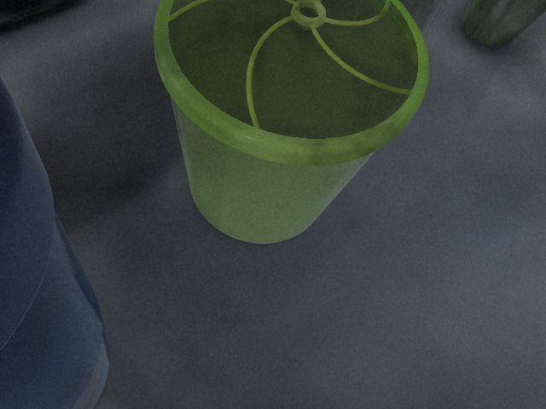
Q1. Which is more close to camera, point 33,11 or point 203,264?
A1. Point 203,264.

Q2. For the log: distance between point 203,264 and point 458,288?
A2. About 10.7 centimeters.

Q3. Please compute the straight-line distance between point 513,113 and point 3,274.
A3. About 26.4 centimeters.

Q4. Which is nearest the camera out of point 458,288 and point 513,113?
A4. Point 458,288.

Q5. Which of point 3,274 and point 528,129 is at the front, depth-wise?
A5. Point 3,274.

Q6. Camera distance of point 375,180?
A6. About 22.9 centimeters.

